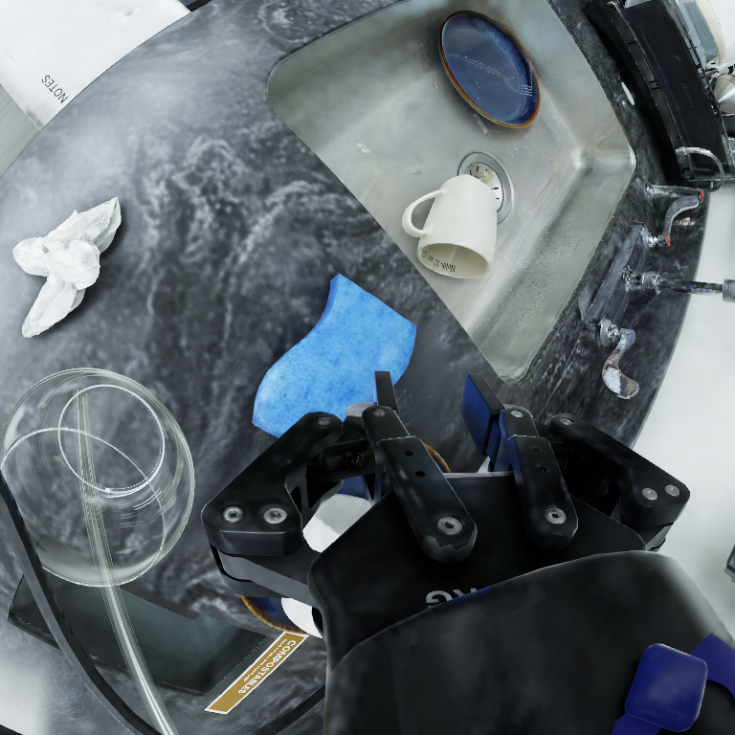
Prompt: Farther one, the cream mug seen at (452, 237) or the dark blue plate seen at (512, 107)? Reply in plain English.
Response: The dark blue plate is farther.

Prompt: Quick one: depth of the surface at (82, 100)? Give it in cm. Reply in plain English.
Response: Its depth is about 15.5 cm.

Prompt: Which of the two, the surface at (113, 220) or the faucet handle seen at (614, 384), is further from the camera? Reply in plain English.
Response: The faucet handle seen at (614, 384) lies farther out.

